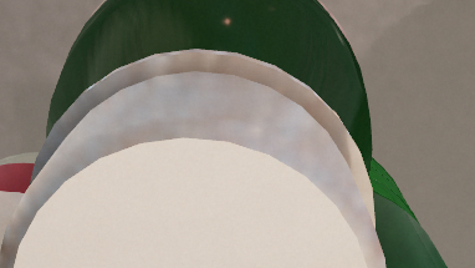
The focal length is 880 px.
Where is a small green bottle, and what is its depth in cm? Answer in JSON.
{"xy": [220, 85], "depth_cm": 7.2}
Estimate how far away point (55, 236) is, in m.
0.063
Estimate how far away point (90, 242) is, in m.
0.063
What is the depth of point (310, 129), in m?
0.071
